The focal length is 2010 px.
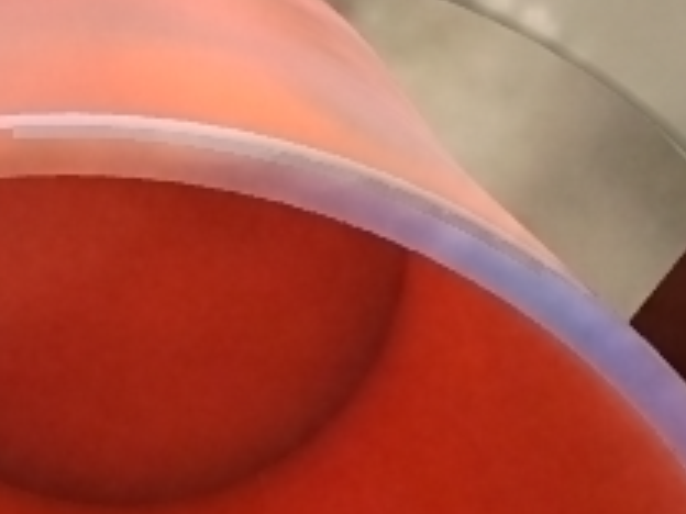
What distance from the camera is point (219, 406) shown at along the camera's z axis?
0.11 meters

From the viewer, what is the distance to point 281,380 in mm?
108

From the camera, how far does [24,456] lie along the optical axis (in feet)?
0.35

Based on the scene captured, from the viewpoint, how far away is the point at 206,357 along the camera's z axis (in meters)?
0.11

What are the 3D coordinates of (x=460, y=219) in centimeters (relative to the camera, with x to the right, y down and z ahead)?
(0.3, -0.1, 5.1)

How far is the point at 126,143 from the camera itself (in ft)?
0.16

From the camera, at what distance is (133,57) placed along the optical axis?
0.202ft

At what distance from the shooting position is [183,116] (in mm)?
51

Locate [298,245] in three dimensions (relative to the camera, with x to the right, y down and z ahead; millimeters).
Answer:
(-2, -1, 105)

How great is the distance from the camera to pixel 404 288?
0.11m

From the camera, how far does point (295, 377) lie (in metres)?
0.11

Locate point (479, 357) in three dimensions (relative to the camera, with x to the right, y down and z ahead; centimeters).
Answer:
(0.6, 0.4, 8.9)
